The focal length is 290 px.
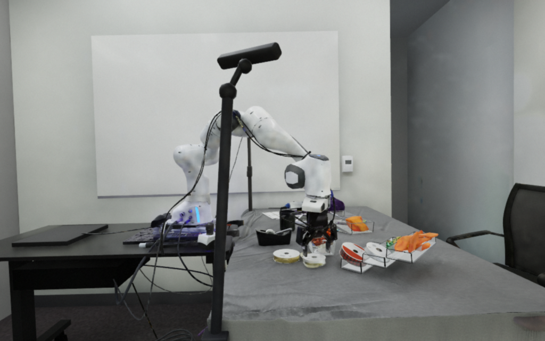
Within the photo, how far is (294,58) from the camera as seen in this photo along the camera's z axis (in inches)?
85.13

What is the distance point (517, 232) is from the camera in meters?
1.625

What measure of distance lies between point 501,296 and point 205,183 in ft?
3.868

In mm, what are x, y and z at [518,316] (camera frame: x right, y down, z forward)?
(581, 346, 679)

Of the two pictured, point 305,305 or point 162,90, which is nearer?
point 305,305

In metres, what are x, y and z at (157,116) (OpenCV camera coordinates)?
(-0.869, -0.404, 2.165)

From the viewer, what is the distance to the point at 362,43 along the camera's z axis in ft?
7.110

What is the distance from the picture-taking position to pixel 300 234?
37.83 inches

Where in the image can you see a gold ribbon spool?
[279,254]

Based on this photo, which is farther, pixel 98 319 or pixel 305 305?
pixel 98 319

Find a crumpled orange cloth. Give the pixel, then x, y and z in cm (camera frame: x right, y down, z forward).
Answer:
(415, 242), at (44.5, 22.5, 89.3)

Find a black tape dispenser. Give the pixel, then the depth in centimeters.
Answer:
(265, 237), 123.5 centimeters

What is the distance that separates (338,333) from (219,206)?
1.330 ft

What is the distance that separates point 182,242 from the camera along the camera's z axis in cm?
126.8

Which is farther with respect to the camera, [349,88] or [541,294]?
[349,88]

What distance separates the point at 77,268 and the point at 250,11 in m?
1.976

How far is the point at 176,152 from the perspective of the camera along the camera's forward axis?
134.2 centimetres

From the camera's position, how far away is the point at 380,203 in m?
2.207

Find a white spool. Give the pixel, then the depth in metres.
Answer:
(313, 257), 1.047 metres

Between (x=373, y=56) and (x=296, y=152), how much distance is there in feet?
4.812

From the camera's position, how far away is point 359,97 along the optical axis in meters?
2.179
